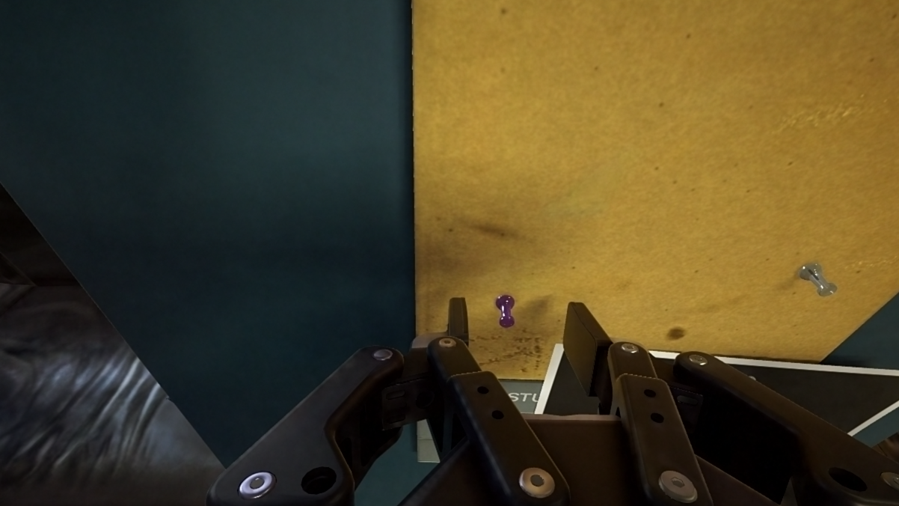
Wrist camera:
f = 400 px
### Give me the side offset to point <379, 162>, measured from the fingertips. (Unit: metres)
Left 0.053 m

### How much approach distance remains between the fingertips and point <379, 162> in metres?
0.009 m

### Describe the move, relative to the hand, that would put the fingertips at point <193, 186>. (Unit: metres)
Left 0.128 m, up 0.056 m, forward 0.013 m

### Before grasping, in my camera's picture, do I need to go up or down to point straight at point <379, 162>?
Up

